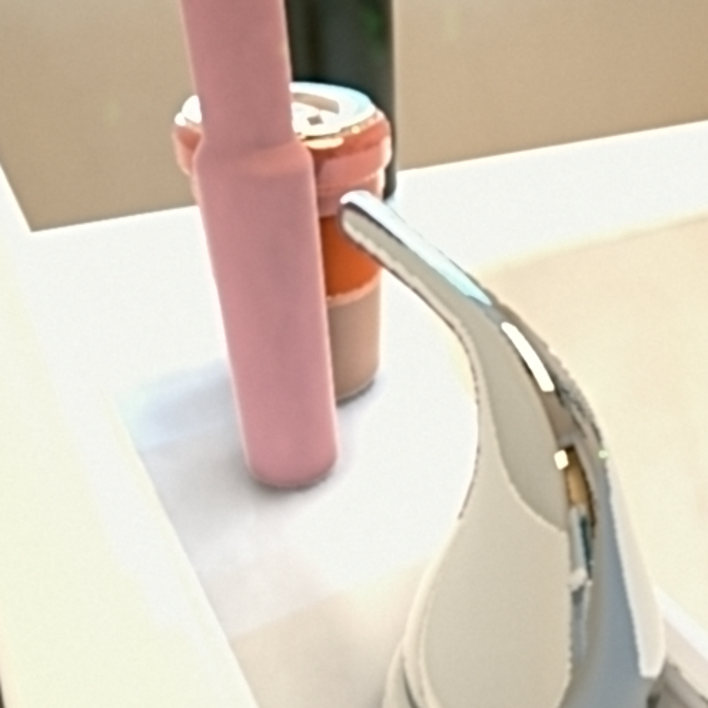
Estimate how far from the lens the faucet handle seen at x=527, y=685 is. Answer: 9.9 cm
What is the distance between the camera and the surface at x=313, y=149? Answer: 17.5 cm
Is the pink tube seen at x=281, y=366 farther from the camera than the surface at x=597, y=479? Answer: yes
What's the camera depth reading for the surface at x=89, y=312? Answer: 26.9 cm
How distant is the faucet handle seen at x=527, y=685 from the pink tube seen at x=281, y=366? Answer: 9.0 cm
Work out how far the surface at x=577, y=52 is from the camera's viewpoint. Answer: 185.0 cm
Distance of the surface at x=597, y=479 relative to the surface at x=313, y=149? Answer: 10.7 cm
Camera-wise, the surface at x=512, y=116 or the surface at x=173, y=645, which is closer? Answer: the surface at x=173, y=645
